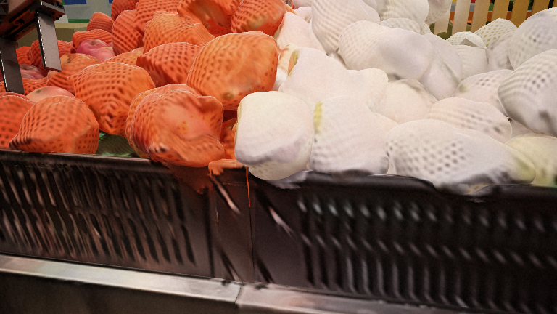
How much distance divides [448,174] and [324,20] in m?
0.301

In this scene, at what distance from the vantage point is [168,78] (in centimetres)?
53.8

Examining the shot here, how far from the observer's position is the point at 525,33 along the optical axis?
48.2 centimetres

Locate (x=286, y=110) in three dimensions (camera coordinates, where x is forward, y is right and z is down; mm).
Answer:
(376, 8, -44)

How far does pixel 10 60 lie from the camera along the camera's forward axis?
61.1 cm

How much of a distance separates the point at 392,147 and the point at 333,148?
5.9 cm

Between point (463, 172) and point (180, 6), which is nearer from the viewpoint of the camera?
point (463, 172)

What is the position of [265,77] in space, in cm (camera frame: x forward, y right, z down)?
(43.5, -1.4, -8.8)

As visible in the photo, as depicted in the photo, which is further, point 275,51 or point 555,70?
point 275,51

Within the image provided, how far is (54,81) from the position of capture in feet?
2.006

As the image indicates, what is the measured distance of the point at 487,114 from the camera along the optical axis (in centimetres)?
40.9

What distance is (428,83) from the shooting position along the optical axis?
0.481m

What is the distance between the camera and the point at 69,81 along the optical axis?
0.517 metres

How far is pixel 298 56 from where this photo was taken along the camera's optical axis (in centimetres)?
44.0

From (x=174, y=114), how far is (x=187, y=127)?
0.020m

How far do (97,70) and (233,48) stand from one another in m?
0.207

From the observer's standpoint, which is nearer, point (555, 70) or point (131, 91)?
point (555, 70)
